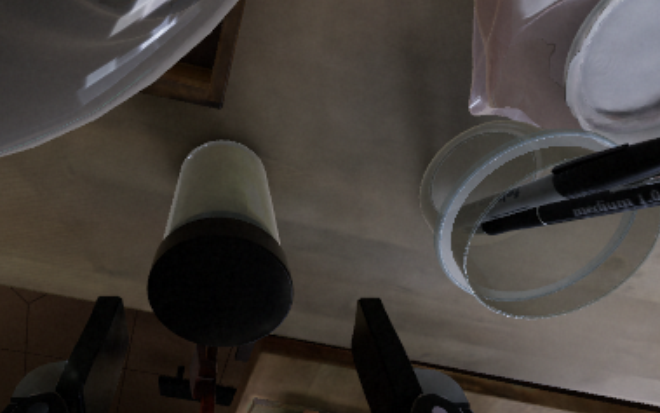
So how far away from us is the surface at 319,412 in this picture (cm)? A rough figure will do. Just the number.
42
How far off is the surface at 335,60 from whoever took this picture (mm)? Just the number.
220
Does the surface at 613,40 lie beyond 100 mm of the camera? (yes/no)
Yes
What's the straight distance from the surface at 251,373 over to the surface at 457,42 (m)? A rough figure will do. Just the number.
0.32
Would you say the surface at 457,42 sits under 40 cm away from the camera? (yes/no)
Yes
